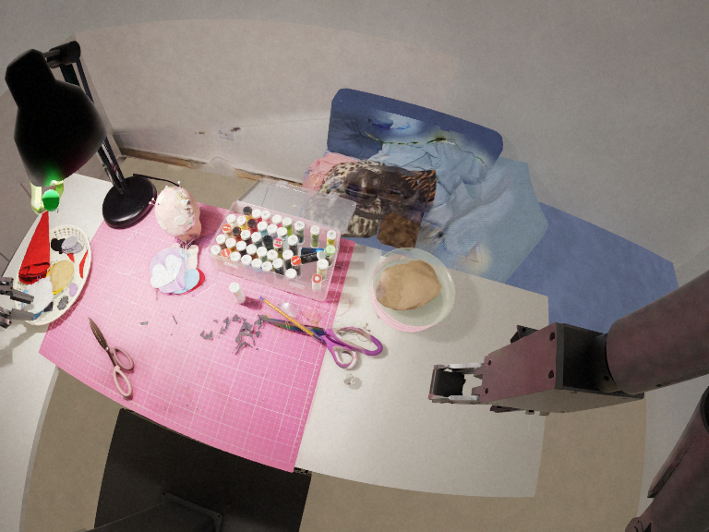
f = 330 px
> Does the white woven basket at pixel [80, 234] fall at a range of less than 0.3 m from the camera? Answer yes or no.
no
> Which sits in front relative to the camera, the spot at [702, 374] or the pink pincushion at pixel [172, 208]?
spot at [702, 374]
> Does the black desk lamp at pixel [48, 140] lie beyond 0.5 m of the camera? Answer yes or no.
no
